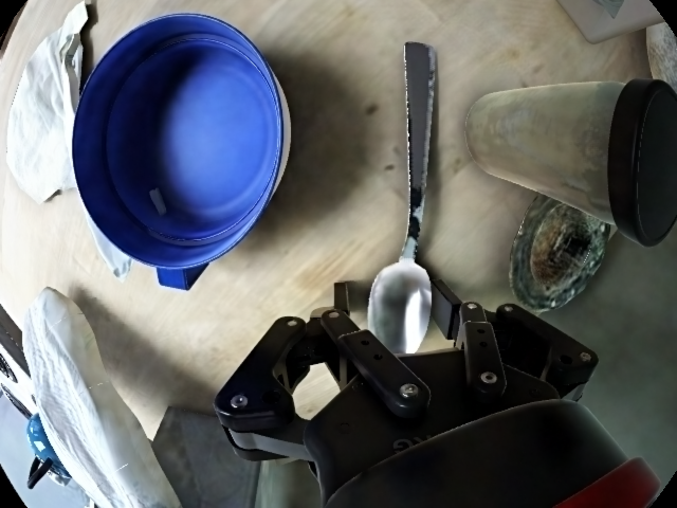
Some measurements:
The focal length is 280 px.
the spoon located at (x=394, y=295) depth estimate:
16.4 centimetres
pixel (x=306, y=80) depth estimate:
11.7 centimetres
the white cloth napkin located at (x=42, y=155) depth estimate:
11.1 centimetres
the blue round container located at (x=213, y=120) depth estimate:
11.8 centimetres
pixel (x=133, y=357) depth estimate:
19.6 centimetres
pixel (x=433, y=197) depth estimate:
14.3 centimetres
